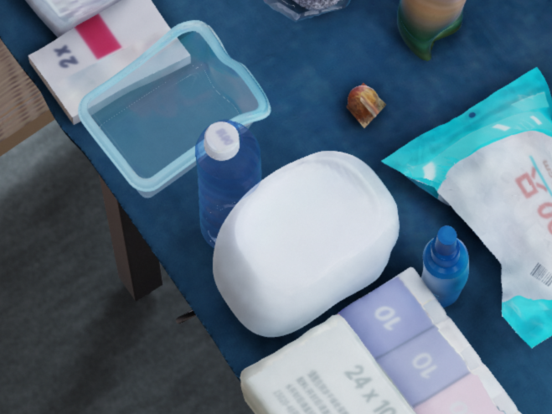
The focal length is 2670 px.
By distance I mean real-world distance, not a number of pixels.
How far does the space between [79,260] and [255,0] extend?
0.793 m

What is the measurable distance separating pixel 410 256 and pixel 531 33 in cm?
25.4

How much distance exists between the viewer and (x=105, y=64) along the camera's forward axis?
2.496m

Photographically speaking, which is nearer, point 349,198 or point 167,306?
point 349,198

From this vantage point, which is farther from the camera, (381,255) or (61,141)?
(61,141)

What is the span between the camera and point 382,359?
235.5 centimetres

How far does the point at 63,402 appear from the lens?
318.9cm

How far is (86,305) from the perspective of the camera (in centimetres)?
323.4

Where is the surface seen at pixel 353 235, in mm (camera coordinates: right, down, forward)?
(68, 24, 2319)

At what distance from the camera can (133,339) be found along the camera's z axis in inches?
126.65

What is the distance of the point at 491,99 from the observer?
8.074ft

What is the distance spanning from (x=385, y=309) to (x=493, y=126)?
0.200 meters

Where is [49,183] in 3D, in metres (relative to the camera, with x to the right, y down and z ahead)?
(-0.278, -0.029, 3.293)

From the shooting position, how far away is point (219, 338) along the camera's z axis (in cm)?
241.7

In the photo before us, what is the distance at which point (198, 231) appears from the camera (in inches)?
96.61

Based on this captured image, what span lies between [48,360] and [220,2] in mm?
800

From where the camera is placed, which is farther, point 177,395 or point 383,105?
point 177,395
